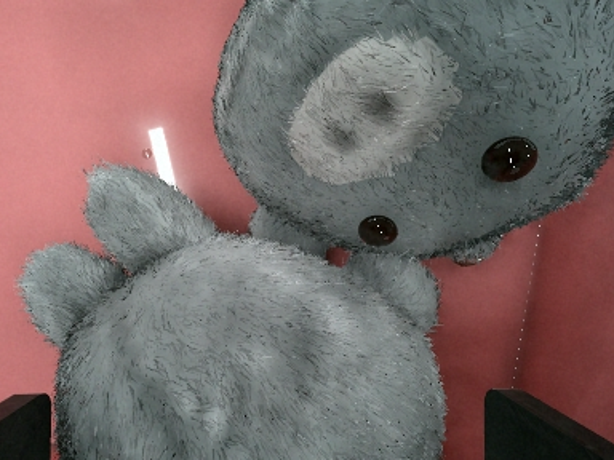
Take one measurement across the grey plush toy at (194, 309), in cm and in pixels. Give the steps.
Physical span ≈ 10.5 cm
Edges: (24, 309), (439, 309)
Span in the image = 439 − 24 = 415 px
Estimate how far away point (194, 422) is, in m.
0.061
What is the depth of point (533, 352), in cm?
13.1
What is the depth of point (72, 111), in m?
0.137
